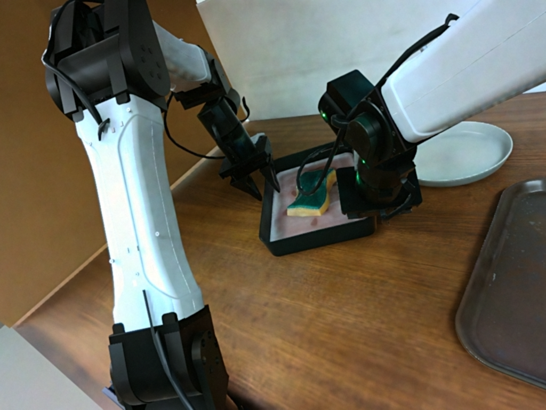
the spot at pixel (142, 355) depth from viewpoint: 274 millimetres.
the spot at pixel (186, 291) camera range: 294 millimetres.
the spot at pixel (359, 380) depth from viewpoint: 360 millimetres.
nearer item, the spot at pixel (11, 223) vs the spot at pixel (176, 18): The spot at pixel (11, 223).
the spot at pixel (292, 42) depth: 868 millimetres.
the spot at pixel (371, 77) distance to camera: 819 millimetres.
